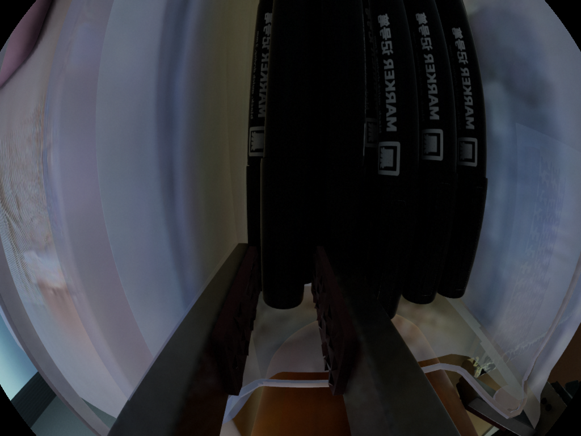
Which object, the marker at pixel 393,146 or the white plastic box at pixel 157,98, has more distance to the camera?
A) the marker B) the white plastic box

A)

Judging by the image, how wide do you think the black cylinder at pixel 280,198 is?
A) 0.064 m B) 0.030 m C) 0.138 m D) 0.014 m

D)

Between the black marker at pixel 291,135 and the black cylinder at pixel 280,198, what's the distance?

0.017 m

